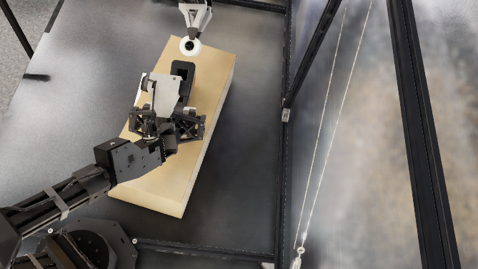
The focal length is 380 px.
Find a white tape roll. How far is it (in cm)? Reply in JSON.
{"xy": [186, 43], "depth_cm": 91.0}
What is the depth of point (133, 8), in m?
1.22
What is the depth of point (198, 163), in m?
0.92
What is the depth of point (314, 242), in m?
0.73
